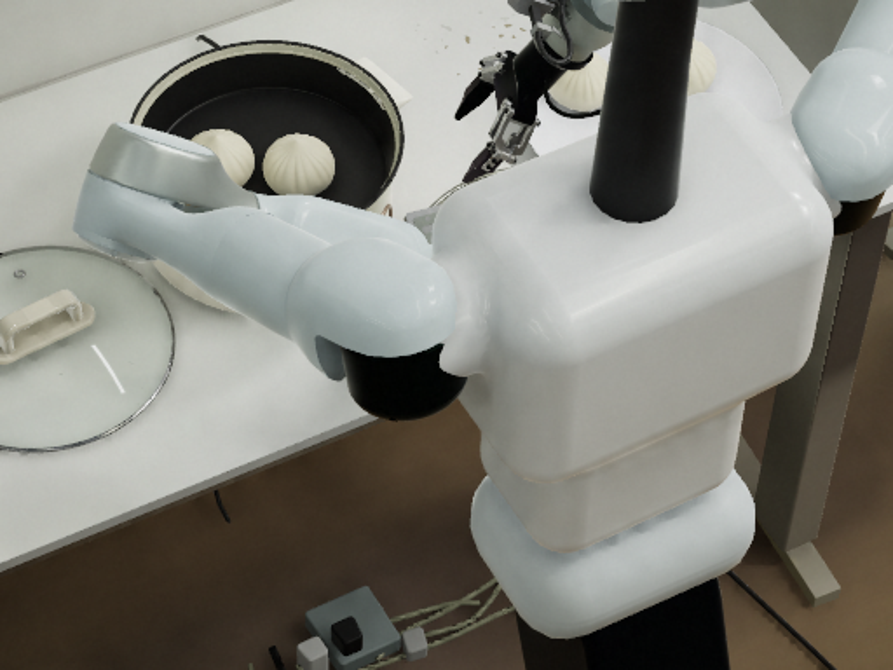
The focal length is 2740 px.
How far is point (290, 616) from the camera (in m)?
3.609
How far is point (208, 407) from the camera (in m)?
2.899
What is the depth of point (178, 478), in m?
2.839
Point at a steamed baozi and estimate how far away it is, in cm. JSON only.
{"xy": [295, 159], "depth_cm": 294.4}
